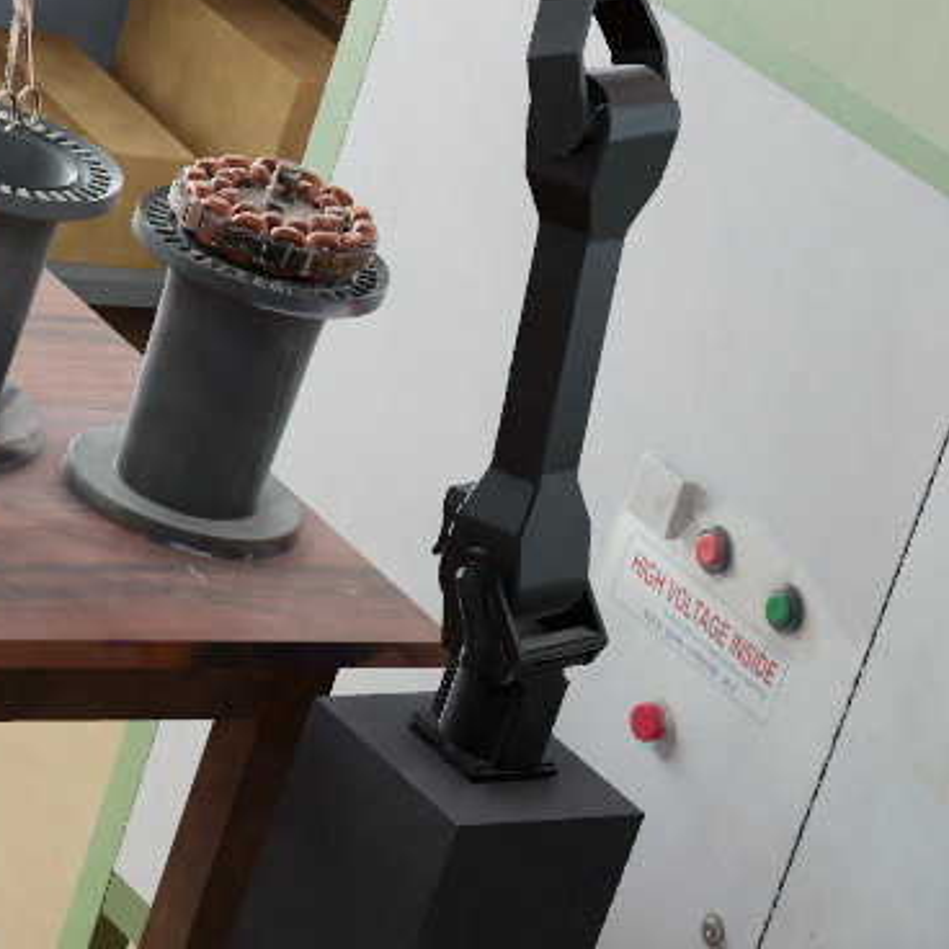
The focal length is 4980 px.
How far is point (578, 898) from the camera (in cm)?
281.4
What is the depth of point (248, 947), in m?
2.87
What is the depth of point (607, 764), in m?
3.39
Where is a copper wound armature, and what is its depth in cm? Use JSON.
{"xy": [318, 243], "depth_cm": 290.8}
